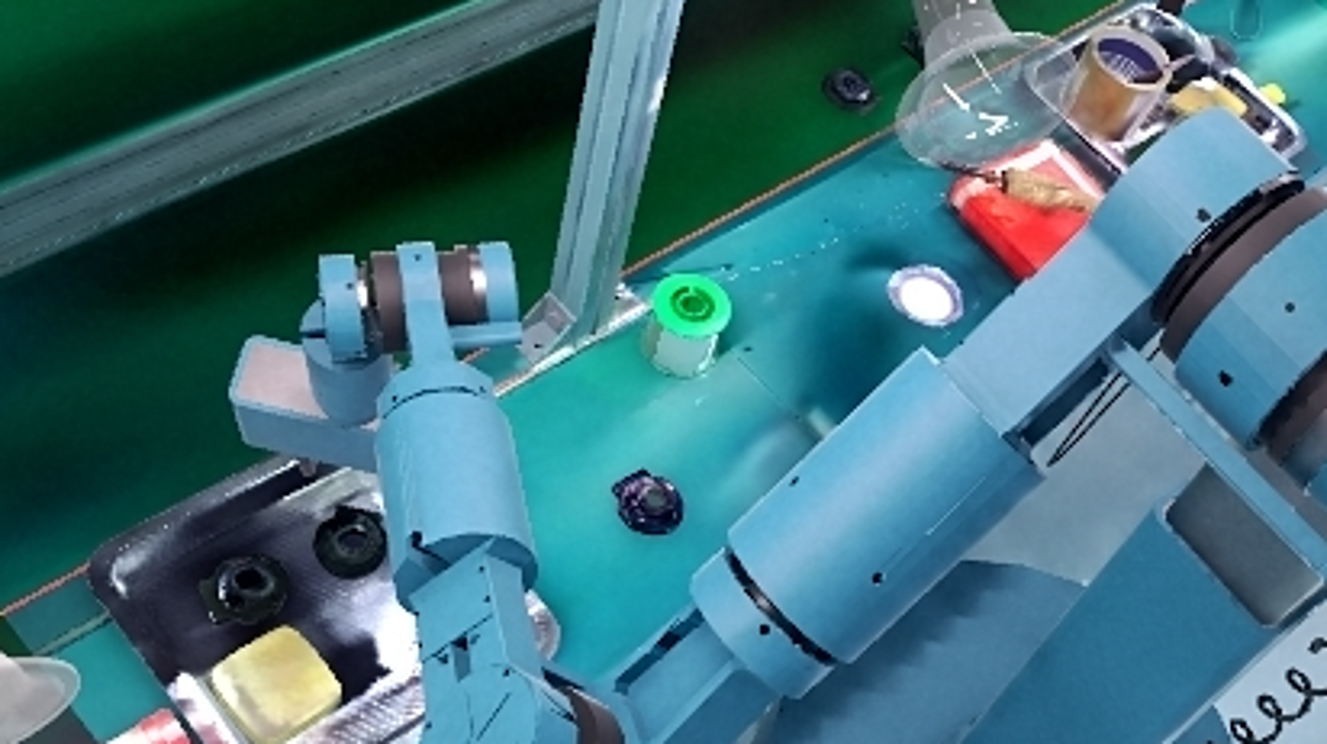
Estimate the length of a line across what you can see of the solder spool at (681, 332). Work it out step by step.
Physical size ≈ 8.7 cm
Edges: (667, 376), (700, 277)
Size in pixels = √((700 - 667)² + (376 - 277)²) = 104 px
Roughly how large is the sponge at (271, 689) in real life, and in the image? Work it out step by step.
Physical size ≈ 6.8 cm
Edges: (232, 716), (321, 657)
Size in pixels = √((321 - 232)² + (716 - 657)²) = 107 px
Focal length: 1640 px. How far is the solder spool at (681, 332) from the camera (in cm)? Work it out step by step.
Distance from the camera = focal length · physical size / size in pixels = 1640 · 8.7 / 104 = 137.2 cm
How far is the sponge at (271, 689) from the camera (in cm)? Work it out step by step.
Distance from the camera = focal length · physical size / size in pixels = 1640 · 6.8 / 107 = 104.2 cm
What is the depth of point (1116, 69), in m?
1.692
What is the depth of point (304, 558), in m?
1.177
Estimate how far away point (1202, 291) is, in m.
0.672
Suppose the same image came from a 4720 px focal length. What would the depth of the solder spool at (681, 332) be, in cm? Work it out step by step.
Distance from the camera = focal length · physical size / size in pixels = 4720 · 8.7 / 104 = 394.8 cm
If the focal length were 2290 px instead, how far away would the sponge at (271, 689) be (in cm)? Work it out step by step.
Distance from the camera = focal length · physical size / size in pixels = 2290 · 6.8 / 107 = 145.5 cm
